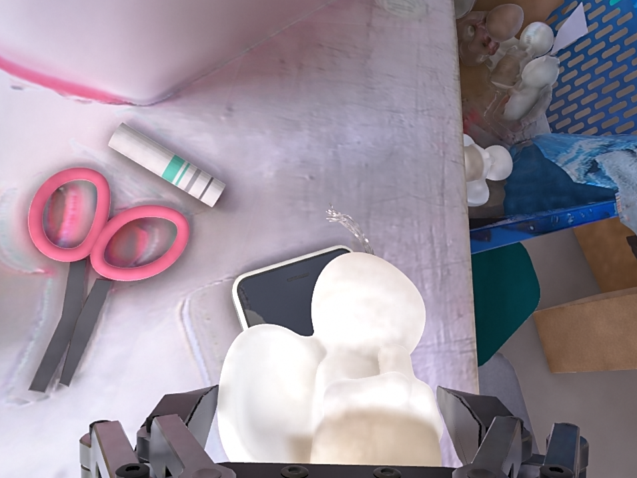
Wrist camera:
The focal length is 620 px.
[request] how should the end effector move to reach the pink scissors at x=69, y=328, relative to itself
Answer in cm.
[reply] left by 12.8; up by 0.5; forward by 8.7
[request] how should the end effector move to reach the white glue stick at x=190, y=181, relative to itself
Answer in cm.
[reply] left by 7.4; up by 7.9; forward by 12.2
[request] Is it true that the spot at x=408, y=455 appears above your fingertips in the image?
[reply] no
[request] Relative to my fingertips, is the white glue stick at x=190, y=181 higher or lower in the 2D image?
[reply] higher
